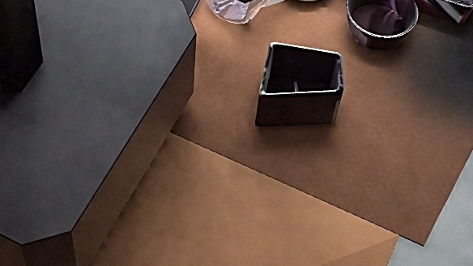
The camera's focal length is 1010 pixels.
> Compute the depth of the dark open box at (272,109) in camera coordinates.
From where the picture was taken, the dark open box at (272,109) is about 7 feet away.
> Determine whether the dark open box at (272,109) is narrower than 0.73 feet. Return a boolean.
True
